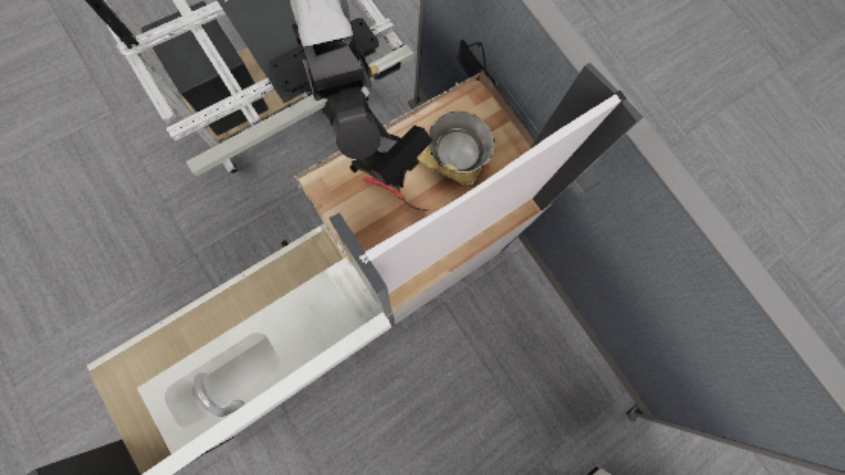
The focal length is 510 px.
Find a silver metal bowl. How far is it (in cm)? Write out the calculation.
Pixel: (453, 144)
Opposite edges: (460, 111), (460, 174)
Span in pixels = 174 − 111 = 63 px
Actual span ≈ 11.6 cm
Depth = focal length × actual span / span in pixels = 510 × 11.6 / 63 = 93.9 cm
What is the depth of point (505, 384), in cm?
143.7
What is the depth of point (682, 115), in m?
1.77
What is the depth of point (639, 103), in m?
1.76
